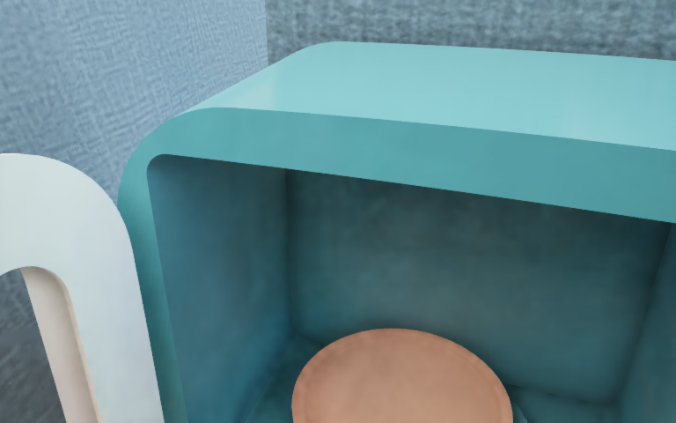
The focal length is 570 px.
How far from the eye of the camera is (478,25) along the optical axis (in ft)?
0.649

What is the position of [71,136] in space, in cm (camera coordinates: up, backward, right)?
(3.4, -25.6, -12.0)

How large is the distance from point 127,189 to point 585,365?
0.602 feet

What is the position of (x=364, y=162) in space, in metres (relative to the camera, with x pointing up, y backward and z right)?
(0.010, -0.120, 0.006)

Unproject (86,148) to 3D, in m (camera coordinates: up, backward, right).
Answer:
(0.029, -0.264, -0.117)

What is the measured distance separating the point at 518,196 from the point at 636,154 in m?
0.022

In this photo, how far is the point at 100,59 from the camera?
0.898 ft

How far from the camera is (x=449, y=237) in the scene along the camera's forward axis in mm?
218

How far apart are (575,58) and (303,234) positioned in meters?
0.124

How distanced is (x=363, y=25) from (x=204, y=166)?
0.282 feet

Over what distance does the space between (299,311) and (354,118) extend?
157 mm

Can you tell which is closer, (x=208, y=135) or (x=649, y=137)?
(x=649, y=137)

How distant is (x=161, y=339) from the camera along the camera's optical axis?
0.542ft

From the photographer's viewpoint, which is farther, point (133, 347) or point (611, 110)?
point (133, 347)

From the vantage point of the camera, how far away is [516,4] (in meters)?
0.191

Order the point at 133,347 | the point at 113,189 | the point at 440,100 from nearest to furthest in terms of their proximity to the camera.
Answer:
the point at 440,100 < the point at 133,347 < the point at 113,189

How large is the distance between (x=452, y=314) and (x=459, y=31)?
11.0 centimetres

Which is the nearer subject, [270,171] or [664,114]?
[664,114]

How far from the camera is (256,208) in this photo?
206 mm

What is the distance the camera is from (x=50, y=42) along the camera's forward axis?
9.72 inches

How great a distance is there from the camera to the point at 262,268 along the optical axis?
220mm

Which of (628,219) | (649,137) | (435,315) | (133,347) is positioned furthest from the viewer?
(435,315)

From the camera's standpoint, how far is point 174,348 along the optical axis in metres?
0.165
